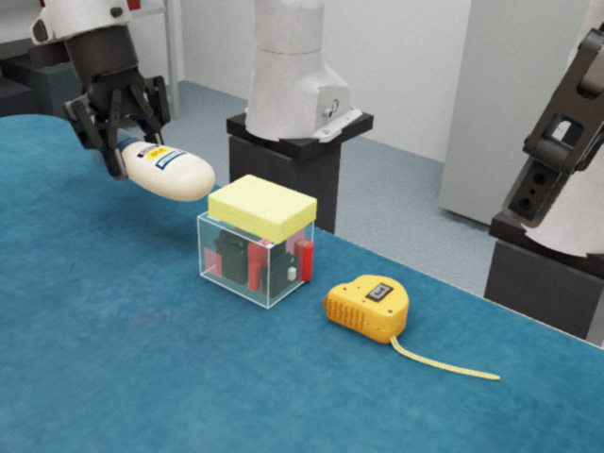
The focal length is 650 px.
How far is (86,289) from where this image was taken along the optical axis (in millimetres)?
718

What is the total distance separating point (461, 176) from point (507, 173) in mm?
166

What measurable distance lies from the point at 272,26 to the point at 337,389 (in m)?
0.602

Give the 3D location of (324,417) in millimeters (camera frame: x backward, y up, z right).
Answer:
(-569, -169, 20)

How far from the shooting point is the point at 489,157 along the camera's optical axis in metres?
2.162

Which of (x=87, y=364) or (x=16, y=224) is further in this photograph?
(x=16, y=224)

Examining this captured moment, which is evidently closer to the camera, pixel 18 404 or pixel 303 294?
pixel 18 404

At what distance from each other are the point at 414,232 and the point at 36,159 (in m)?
1.521

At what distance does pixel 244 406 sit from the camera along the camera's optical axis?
22.71 inches

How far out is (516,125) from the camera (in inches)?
81.11

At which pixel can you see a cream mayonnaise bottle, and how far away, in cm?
(174,169), 73.4 cm

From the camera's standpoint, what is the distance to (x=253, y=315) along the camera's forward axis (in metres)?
0.689

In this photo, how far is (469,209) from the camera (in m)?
2.287

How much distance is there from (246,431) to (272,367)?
0.270 ft

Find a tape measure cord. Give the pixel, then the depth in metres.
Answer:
(452, 369), 0.625 metres

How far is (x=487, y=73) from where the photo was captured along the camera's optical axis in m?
2.057

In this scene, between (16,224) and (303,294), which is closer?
(303,294)

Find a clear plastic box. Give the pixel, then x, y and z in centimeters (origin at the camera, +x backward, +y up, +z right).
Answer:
(242, 264), at (-69.5, -4.1, -6.5)

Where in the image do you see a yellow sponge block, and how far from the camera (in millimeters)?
(266, 206), 680 millimeters

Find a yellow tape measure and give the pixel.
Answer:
(380,310)

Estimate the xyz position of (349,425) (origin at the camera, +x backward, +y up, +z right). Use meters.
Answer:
(-0.563, -0.173, 0.042)

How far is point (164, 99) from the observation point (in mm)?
814
